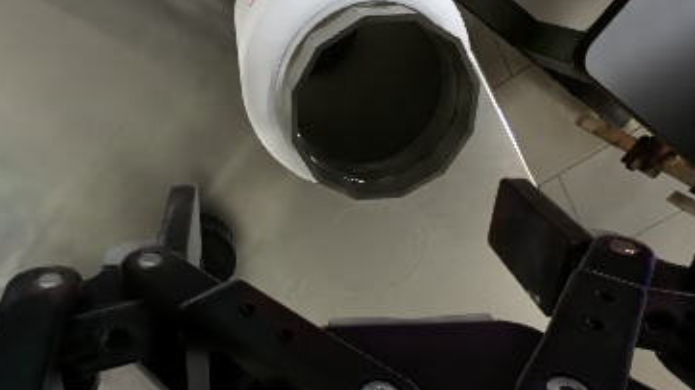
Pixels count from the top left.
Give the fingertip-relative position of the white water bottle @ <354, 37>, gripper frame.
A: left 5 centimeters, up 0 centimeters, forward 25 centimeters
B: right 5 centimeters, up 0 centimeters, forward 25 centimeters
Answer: B: right 5 centimeters, up 0 centimeters, forward 25 centimeters
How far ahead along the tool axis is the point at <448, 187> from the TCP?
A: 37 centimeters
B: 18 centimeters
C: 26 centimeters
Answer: C: 26 centimeters
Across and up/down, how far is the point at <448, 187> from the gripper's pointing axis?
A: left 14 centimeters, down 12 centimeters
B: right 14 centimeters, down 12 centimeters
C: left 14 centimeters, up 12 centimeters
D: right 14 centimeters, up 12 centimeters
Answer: B: right 14 centimeters, down 12 centimeters
